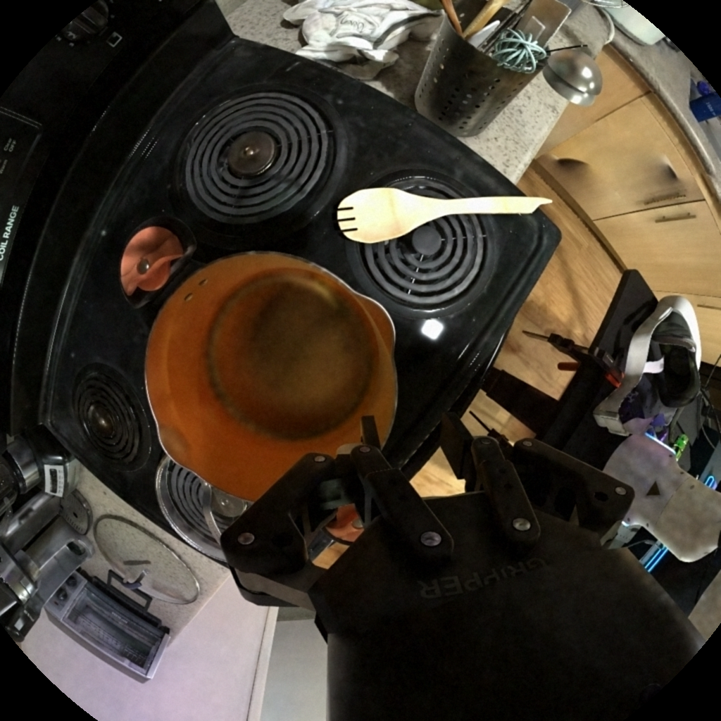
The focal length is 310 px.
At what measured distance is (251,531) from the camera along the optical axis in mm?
72

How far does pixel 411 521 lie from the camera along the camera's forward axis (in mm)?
72

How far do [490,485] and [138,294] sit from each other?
263 millimetres

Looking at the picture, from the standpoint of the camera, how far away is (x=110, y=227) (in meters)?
0.310

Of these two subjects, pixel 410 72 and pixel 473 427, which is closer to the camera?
pixel 410 72

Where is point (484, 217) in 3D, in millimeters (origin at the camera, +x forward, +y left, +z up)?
(328, -152, 176)

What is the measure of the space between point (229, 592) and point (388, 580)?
156.7cm

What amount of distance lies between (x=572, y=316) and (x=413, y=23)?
1.468 m

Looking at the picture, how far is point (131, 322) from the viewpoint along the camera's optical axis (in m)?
0.342

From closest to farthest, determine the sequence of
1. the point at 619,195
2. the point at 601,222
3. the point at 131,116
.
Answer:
1. the point at 131,116
2. the point at 619,195
3. the point at 601,222

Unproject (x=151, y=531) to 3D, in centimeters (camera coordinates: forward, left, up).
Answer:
(47.3, 44.0, -36.0)

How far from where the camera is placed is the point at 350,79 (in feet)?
0.907

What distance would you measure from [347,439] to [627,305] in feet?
1.639

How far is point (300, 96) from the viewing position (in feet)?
0.939

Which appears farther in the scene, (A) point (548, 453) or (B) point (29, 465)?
(B) point (29, 465)

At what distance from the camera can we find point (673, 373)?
37.6 centimetres

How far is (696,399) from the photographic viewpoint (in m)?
0.419
